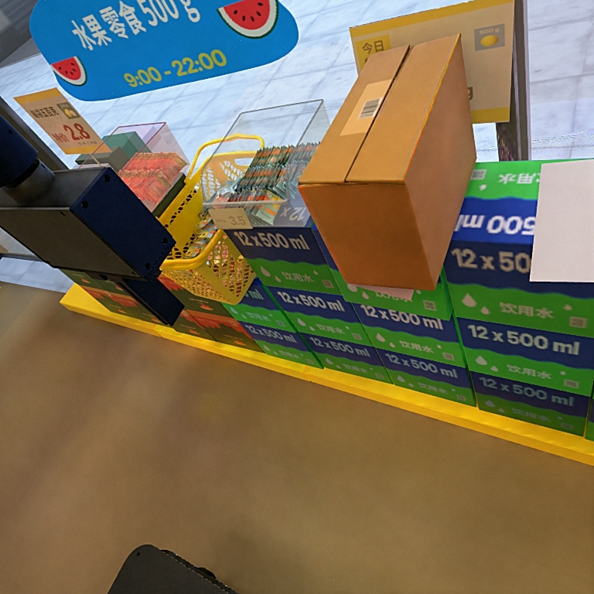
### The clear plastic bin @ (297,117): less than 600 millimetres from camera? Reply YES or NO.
NO

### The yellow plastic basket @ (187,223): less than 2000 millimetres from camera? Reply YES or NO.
YES

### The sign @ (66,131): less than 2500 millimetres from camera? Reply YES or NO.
YES

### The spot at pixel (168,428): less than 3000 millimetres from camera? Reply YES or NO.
YES

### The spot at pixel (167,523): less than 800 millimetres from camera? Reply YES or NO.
NO

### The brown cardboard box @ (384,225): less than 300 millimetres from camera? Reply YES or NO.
NO

